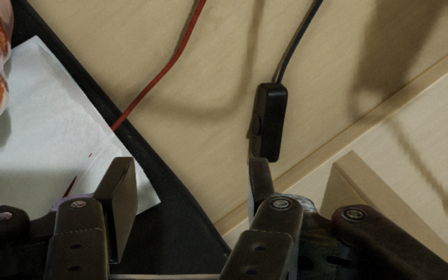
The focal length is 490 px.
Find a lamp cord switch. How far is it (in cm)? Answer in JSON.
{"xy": [266, 98], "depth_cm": 32.7}
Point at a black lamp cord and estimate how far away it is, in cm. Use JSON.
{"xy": [310, 15], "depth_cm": 31.8}
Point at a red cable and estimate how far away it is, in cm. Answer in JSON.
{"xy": [182, 46], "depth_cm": 29.7}
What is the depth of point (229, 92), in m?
0.34
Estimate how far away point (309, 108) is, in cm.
36.3
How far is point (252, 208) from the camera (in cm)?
14.7
